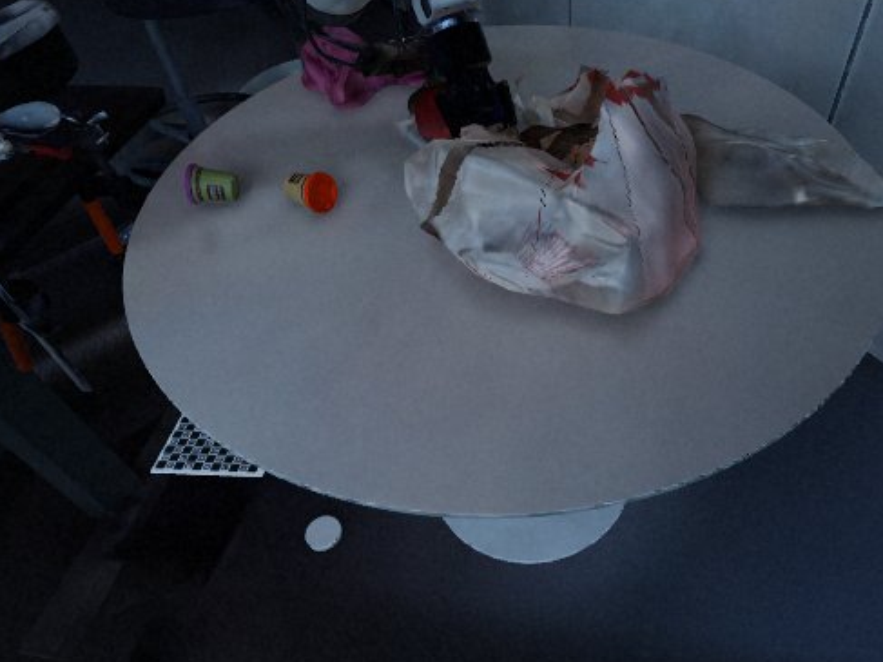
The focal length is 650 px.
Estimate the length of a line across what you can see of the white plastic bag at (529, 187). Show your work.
True size ≈ 33.3 cm
Edges: (404, 184), (695, 193)
Size in pixels = √((695 − 404)² + (193 − 184)²) = 291 px
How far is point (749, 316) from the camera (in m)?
0.72
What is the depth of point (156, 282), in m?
0.79
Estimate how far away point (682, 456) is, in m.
0.61
